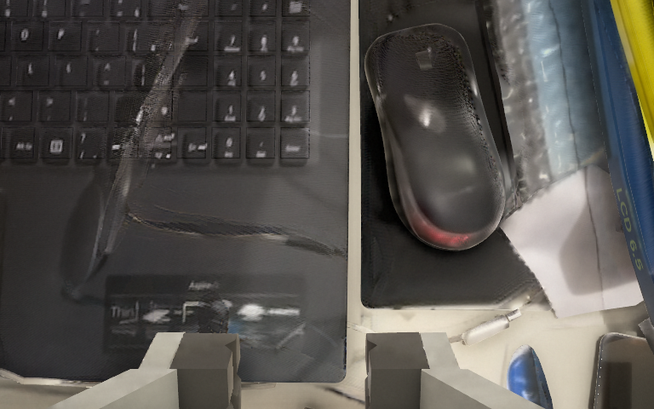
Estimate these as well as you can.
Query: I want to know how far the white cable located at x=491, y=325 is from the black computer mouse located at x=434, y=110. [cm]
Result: ~10.7 centimeters
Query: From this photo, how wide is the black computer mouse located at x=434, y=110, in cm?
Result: ~5.1 centimeters
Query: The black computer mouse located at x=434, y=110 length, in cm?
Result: ~11.4 centimeters
